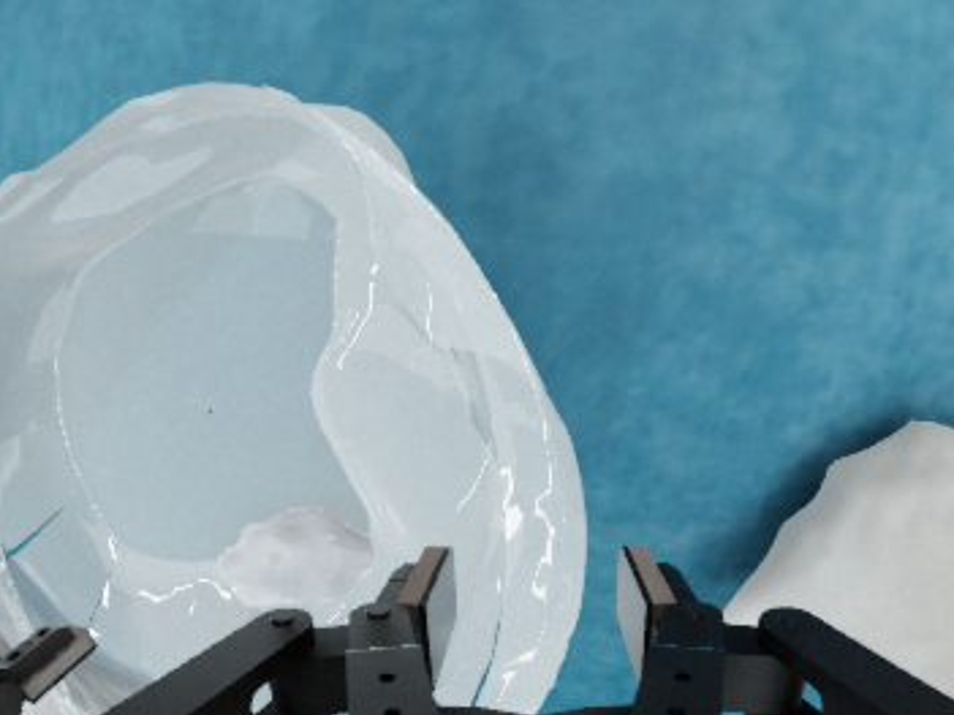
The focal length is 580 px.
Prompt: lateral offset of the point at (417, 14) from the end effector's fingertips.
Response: 4.9 centimeters left.

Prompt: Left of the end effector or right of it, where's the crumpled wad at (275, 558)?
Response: Left.

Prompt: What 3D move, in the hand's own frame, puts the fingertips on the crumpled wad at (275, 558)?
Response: 13.0 centimeters left, then 4.3 centimeters down, then 11.2 centimeters forward.

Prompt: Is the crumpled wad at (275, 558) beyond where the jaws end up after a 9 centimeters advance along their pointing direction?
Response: Yes.

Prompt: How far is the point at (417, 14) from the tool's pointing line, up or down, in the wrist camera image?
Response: 19.6 centimeters up.

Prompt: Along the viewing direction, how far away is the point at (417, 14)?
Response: Around 19.7 centimeters.

